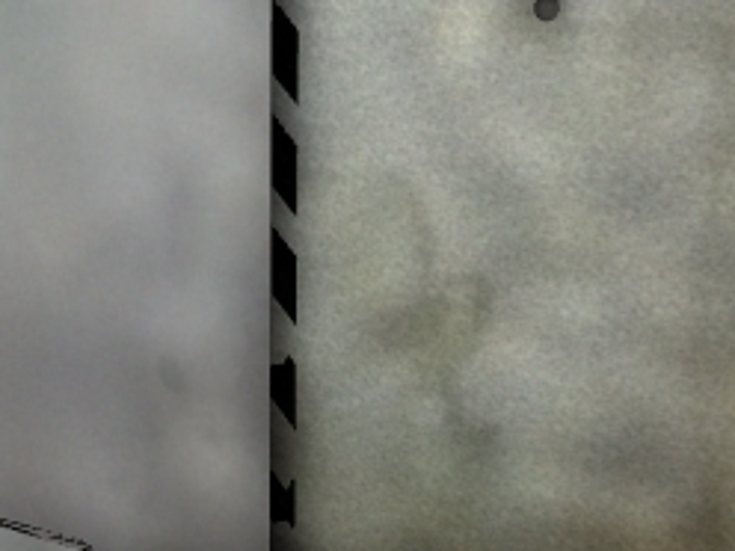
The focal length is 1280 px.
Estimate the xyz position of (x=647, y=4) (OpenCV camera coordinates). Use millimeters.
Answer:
(398, -386, 1837)

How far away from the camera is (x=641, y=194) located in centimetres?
190.3

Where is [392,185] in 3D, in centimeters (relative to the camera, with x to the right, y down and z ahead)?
(4.0, -14.6, 207.4)

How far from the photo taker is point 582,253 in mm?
1963

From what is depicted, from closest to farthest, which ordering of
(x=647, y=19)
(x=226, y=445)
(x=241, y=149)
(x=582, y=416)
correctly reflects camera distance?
(x=647, y=19) → (x=582, y=416) → (x=241, y=149) → (x=226, y=445)

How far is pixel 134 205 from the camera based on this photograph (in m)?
2.308

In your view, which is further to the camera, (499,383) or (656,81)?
(499,383)

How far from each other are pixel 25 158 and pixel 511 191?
3.161ft

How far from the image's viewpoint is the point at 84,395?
96.79 inches

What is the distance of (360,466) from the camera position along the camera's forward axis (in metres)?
2.221

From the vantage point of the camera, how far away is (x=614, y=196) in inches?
75.64

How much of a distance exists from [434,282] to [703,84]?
0.527 meters

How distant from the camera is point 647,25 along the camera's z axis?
6.048ft

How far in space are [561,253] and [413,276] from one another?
0.830 ft

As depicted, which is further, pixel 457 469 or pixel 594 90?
pixel 457 469

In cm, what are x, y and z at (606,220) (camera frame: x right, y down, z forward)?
(35.4, -8.2, 193.5)

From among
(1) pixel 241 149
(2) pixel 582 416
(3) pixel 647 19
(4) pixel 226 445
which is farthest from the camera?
(4) pixel 226 445

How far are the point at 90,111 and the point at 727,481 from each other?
49.14 inches

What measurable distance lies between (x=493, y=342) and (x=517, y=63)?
44.2 cm

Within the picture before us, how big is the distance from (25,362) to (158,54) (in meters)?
0.702

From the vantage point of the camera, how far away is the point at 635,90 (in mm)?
1872

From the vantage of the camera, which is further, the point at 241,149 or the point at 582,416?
the point at 241,149

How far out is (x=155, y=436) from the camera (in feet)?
7.886
